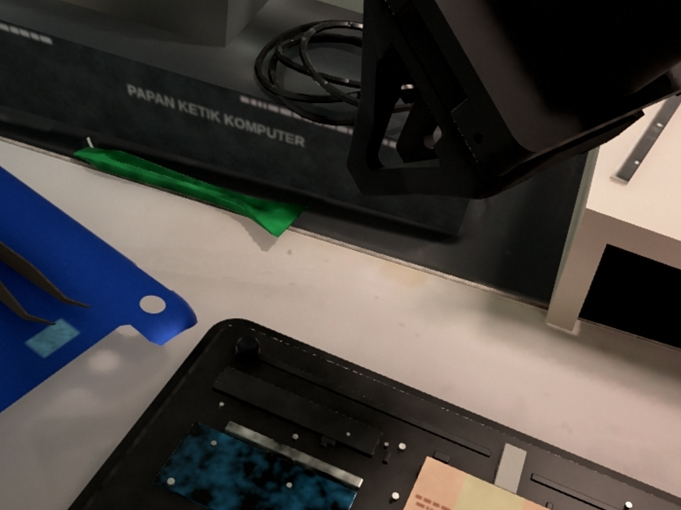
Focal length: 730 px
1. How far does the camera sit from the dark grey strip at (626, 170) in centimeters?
The picture puts the dark grey strip at (626, 170) at a depth of 33.6 centimeters.
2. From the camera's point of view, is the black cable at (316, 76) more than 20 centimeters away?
yep
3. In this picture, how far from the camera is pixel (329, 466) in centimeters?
The camera is separated from pixel (329, 466) by 25.8 centimeters.
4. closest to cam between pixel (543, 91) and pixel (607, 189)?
Between pixel (543, 91) and pixel (607, 189), the one more in the foreground is pixel (543, 91).
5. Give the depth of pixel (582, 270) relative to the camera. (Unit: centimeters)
Along the camera's viewing axis, pixel (582, 270) is 33.1 centimeters out.
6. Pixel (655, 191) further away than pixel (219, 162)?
nope
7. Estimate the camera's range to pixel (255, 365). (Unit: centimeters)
Along the camera's viewing axis, pixel (255, 365) is 28.9 centimeters out.
